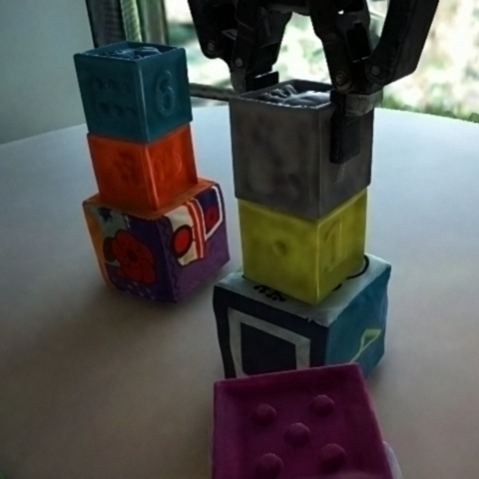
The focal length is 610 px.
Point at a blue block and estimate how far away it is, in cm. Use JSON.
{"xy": [119, 88], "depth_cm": 41.1}
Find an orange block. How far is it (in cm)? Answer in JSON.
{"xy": [126, 173], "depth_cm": 44.5}
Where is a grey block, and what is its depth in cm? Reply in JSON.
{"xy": [293, 159], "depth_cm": 29.9}
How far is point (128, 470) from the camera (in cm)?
34.2
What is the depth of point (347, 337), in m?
0.349
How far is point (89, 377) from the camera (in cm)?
40.7
